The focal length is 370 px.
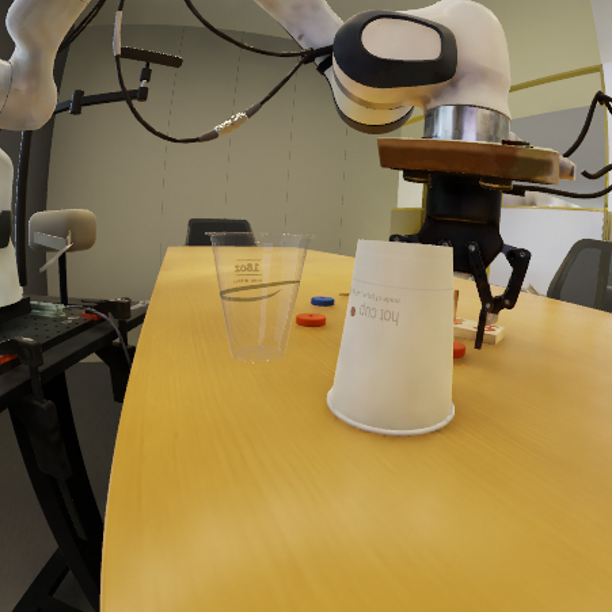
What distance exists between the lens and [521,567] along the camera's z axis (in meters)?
0.097

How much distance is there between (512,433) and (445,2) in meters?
0.383

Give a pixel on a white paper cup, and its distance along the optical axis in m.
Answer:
(403, 367), 0.200 m

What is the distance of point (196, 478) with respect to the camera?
15.8 cm

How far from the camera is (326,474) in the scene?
0.550 ft

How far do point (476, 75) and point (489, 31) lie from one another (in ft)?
0.180

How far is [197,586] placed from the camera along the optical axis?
3.82 inches

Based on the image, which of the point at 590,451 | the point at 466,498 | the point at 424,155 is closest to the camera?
the point at 466,498

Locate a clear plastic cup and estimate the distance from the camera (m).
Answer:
[273, 261], 0.283 m

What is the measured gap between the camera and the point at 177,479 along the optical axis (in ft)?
0.510

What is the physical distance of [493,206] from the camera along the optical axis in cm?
29.5

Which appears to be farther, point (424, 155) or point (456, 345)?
point (456, 345)

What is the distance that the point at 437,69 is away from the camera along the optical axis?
259mm

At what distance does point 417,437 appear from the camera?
7.91 inches

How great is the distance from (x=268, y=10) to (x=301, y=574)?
0.511m

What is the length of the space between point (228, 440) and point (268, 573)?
9.5 centimetres

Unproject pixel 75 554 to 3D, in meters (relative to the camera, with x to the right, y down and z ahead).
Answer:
(-0.451, 0.463, 0.504)

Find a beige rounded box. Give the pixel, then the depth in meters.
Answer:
[76, 225], 0.622 meters

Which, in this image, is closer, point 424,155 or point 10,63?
point 424,155

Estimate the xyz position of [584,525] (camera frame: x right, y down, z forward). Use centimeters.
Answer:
(12.0, 9.8, 11.0)
